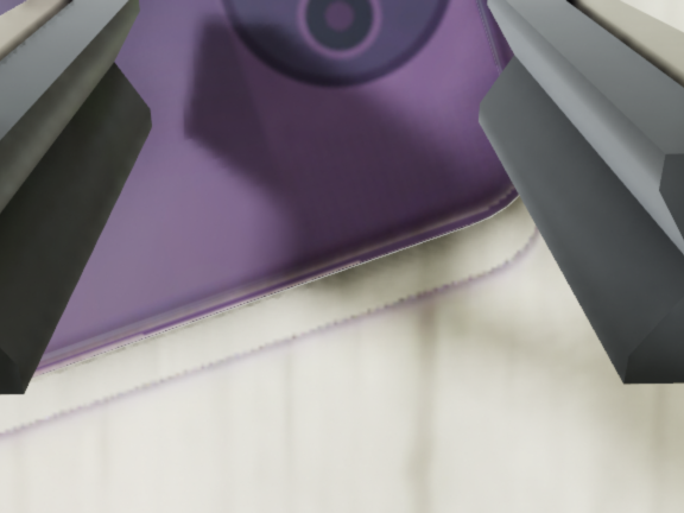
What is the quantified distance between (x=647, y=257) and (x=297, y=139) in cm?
9.0

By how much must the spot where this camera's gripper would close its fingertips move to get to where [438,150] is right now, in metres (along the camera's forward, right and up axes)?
(0.028, 0.021, -0.011)

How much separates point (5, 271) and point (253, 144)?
3.34 inches

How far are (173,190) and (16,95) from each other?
0.262 ft

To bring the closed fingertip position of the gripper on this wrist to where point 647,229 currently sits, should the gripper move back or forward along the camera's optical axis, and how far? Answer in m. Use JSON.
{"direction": "back", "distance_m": 0.052}

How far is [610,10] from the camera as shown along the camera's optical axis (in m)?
0.10

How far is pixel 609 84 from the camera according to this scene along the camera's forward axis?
0.255 feet

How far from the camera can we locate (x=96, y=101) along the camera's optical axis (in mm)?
111

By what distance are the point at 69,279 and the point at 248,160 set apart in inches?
2.94

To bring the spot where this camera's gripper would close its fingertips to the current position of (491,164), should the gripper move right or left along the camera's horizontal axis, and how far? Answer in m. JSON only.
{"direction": "right", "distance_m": 0.031}

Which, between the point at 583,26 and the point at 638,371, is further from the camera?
the point at 583,26

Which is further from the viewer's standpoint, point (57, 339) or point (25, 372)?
point (57, 339)

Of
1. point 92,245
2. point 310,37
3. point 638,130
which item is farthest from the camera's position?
point 310,37

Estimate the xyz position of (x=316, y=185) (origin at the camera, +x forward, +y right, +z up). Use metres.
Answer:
(0.156, -0.005, 0.013)

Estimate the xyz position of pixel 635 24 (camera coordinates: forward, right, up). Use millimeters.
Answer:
(95, 32, 25)

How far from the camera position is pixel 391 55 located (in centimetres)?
15.4

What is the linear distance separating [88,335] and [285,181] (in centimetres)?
4.6

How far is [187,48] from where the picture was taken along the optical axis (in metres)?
0.15

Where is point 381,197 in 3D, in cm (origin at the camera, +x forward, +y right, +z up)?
(15.7, 0.7, 1.1)

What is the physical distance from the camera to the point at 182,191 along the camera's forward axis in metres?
0.16

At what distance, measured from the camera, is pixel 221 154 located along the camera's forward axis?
0.509ft

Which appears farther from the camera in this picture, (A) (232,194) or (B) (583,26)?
(A) (232,194)

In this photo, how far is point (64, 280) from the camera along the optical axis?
0.08 meters

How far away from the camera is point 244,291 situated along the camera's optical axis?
158 millimetres

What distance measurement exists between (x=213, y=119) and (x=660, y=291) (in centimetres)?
10.1

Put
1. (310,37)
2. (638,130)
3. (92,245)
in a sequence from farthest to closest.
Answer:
(310,37) → (92,245) → (638,130)

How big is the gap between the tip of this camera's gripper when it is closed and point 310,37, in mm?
26
